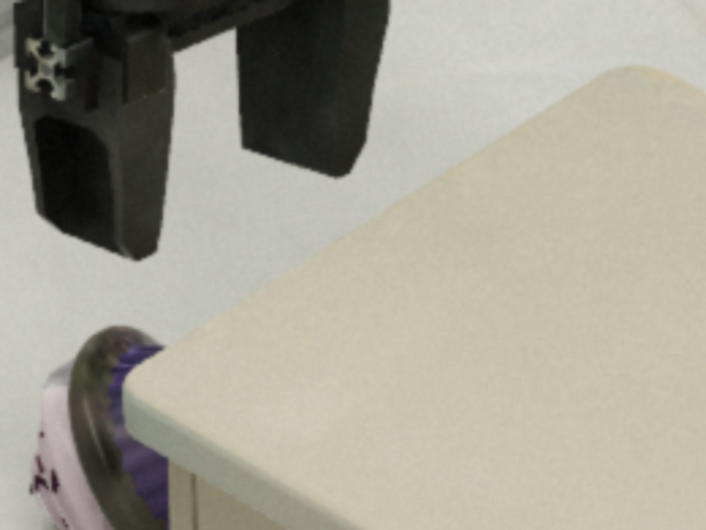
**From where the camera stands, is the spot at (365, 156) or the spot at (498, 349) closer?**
the spot at (498, 349)

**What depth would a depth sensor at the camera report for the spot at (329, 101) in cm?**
110cm

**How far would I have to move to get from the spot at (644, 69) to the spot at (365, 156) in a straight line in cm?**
17cm

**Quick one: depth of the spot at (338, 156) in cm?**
110cm

